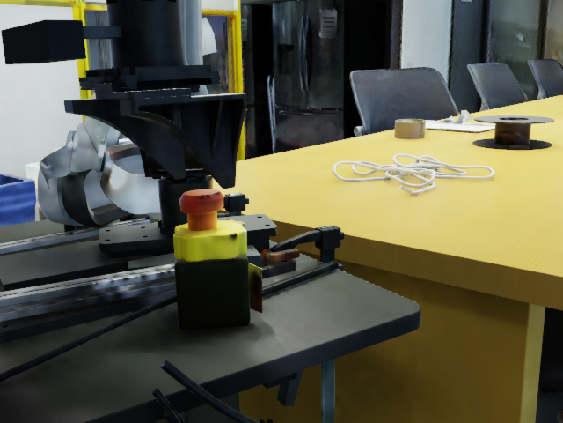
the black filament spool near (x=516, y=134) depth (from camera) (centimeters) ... 162.8
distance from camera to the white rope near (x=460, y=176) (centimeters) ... 123.3
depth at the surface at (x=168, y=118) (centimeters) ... 47.1
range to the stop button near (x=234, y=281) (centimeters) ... 56.4
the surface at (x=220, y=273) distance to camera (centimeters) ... 56.1
